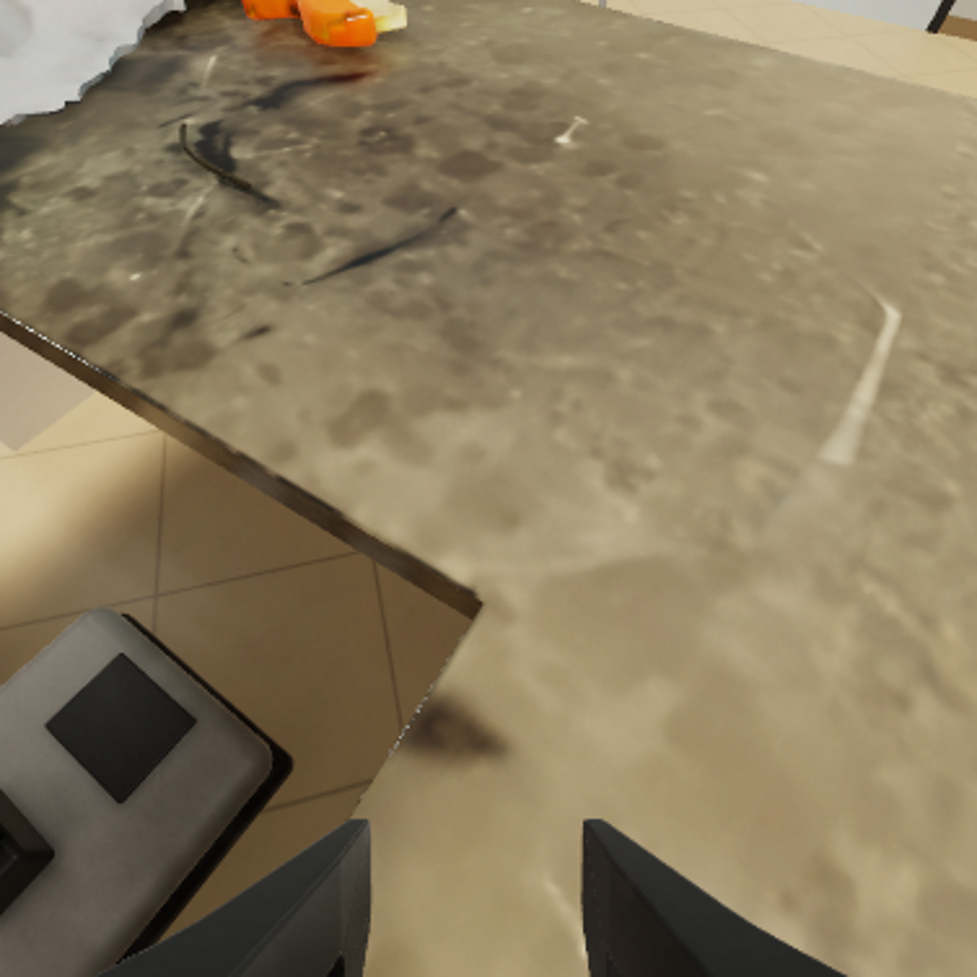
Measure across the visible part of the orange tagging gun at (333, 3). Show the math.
True size ~ 12.2 cm
Endpoints: (243, 3), (393, 3)
Apparent size = 393 - 243 = 150 px
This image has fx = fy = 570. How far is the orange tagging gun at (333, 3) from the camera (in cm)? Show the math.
Distance = focal length * true size / apparent size = 570 * 12.2 / 150 = 46.4 cm
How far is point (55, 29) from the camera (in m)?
0.429
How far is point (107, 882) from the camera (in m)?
0.834
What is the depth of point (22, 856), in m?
0.786
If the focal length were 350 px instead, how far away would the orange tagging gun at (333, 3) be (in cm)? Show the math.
Distance = focal length * true size / apparent size = 350 * 12.2 / 150 = 28.5 cm
